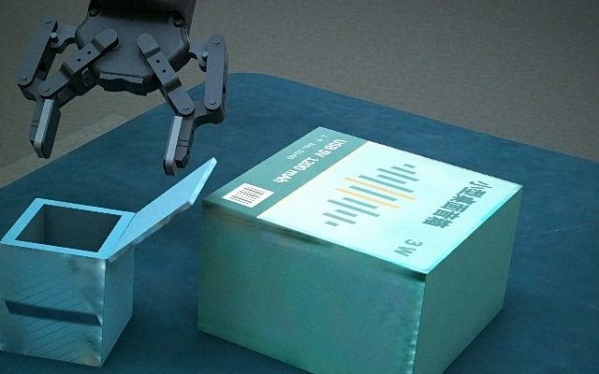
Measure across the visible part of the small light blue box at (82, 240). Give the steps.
Physical size ≈ 8.2 cm
Endpoints: (26, 209), (133, 268)
Size in the image = sqrt((133 - 26)^2 + (268 - 209)^2) = 122 px
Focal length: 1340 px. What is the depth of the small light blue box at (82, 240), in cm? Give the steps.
Distance = focal length * physical size / size in the image = 1340 * 8.2 / 122 = 90.1 cm
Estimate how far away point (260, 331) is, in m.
0.888
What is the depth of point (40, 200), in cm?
90.1
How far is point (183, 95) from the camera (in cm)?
93.2
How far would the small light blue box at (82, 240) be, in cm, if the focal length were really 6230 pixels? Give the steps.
Distance = focal length * physical size / size in the image = 6230 * 8.2 / 122 = 418.7 cm
